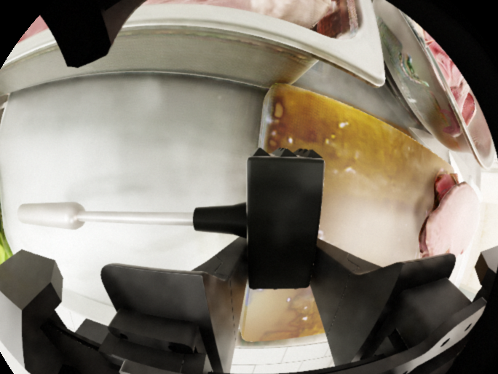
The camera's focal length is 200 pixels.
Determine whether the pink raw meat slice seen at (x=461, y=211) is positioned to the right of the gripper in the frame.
Yep
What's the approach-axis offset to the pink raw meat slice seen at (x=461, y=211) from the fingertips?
Something like 5.8 centimeters.
